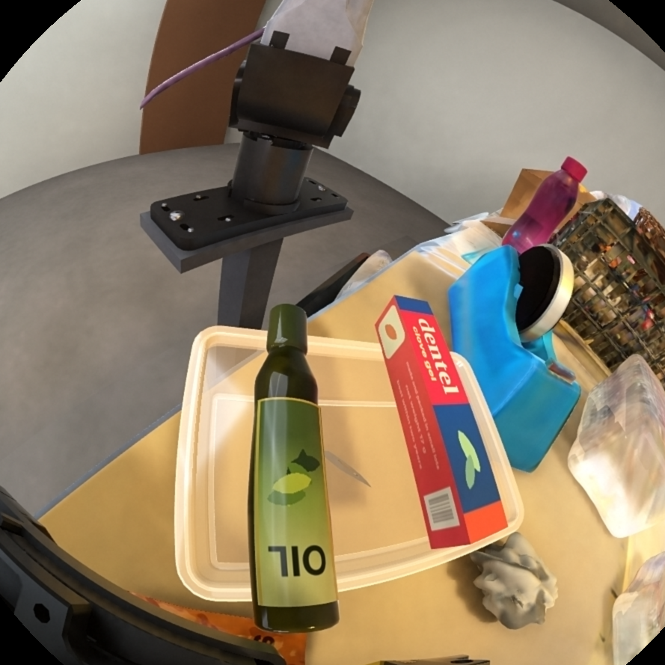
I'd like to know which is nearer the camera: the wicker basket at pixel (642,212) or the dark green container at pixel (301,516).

The dark green container.

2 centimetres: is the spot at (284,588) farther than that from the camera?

Yes.

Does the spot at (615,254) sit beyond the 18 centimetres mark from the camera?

Yes.

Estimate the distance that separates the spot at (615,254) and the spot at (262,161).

44.3 centimetres.

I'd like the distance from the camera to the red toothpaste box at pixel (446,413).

9.8 centimetres.

